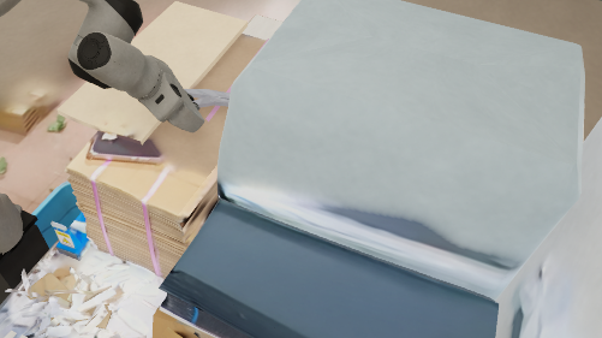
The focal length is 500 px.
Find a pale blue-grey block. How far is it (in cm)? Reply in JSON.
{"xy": [469, 114], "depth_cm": 72.8}
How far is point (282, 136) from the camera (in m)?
0.820
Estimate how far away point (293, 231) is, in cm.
89.5
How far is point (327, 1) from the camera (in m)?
0.926
